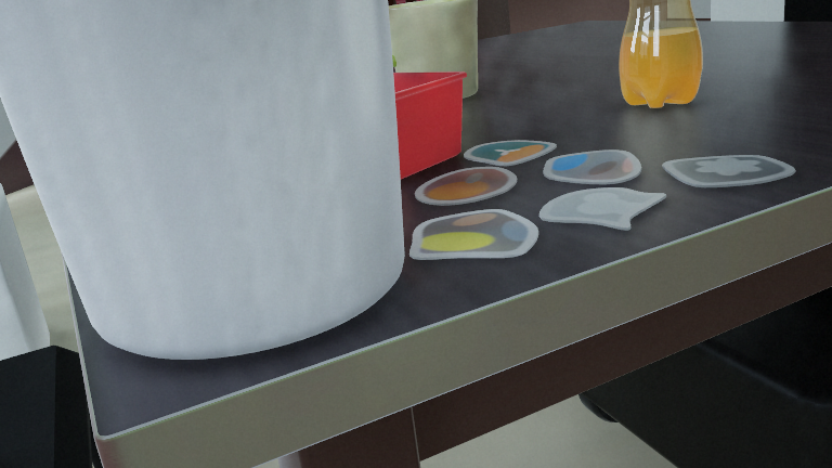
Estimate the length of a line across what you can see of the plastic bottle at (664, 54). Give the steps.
True size ≈ 6.3 cm
Edge pixels: (619, 54), (703, 54)
Size in the image = 703 - 619 = 84 px
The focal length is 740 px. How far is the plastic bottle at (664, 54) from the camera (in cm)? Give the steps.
Distance = focal length * true size / size in the image = 740 * 6.3 / 84 = 55.5 cm
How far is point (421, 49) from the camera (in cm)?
71.6
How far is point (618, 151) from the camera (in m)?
0.481
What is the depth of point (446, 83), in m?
0.498
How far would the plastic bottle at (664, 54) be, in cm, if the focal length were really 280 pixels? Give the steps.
Distance = focal length * true size / size in the image = 280 * 6.3 / 84 = 21.0 cm
